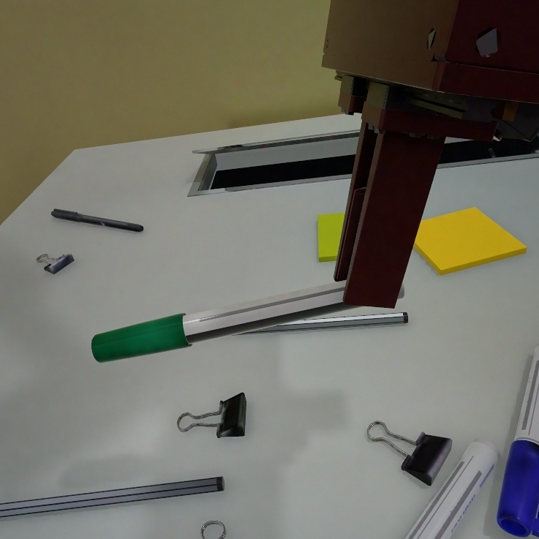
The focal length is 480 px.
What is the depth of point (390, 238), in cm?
18.7
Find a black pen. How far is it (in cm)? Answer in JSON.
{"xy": [72, 216], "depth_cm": 56.7}
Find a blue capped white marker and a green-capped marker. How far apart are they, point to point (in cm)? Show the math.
Blue capped white marker: pixel (457, 499), depth ≈ 22.8 cm
Green-capped marker: pixel (264, 317), depth ≈ 21.1 cm
Offset in the image plane ≈ 12.9 cm
Depth offset = 22.8 − 21.1 = 1.7 cm
Total distance = √(offset in the image plane² + depth offset²) = √(12.9² + 1.7²) = 13.0 cm
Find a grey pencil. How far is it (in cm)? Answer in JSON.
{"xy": [210, 485], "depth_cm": 26.4}
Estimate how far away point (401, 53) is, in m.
0.125
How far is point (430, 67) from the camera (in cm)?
10.6
